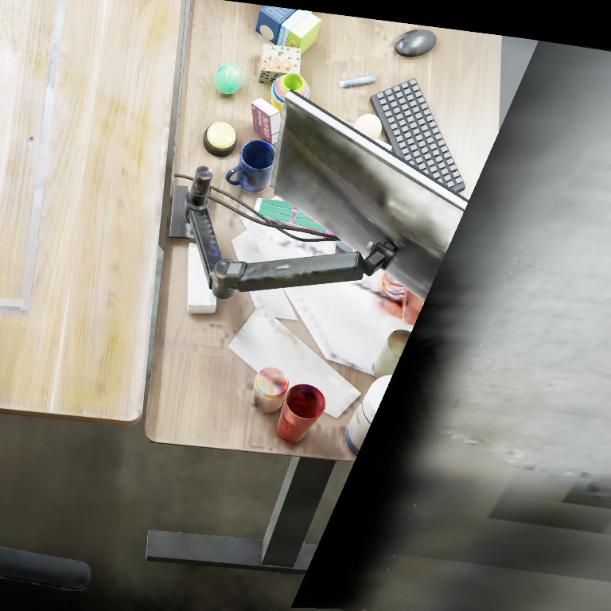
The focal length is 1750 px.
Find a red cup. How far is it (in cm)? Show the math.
Position in the image: (299, 396)
Edge pixels: (284, 401), (312, 424)
Size in pixels = √((312 − 284)² + (424 − 401)²) = 36 px
Actual size ≈ 7.5 cm
Distance = focal length × actual size / size in pixels = 1750 × 7.5 / 36 = 364.6 cm
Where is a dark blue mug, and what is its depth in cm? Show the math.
Position in the image: (248, 180)
Edge pixels: (242, 190), (266, 142)
Size in pixels = √((266 − 242)² + (190 − 142)²) = 54 px
Actual size ≈ 12.0 cm
Distance = focal length × actual size / size in pixels = 1750 × 12.0 / 54 = 388.9 cm
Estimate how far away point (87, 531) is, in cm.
425.6
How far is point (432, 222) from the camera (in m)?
3.366
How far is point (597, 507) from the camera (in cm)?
367.1
